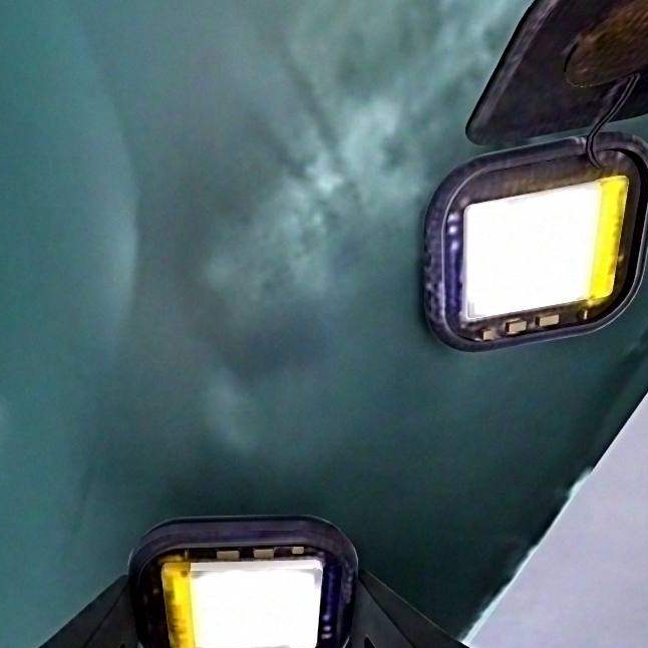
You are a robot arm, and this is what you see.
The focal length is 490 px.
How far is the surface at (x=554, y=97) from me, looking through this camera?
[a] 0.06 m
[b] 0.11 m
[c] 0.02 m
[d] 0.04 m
[b] 0.11 m
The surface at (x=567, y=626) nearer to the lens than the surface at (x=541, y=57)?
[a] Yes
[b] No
[b] No
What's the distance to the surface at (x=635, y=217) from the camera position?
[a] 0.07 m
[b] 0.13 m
[b] 0.13 m
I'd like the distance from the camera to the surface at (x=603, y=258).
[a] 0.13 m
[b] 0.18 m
[a] 0.13 m
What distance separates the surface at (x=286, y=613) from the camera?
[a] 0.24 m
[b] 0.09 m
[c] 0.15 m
[b] 0.09 m
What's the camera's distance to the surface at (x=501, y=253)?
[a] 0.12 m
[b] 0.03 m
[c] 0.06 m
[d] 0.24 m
[a] 0.12 m
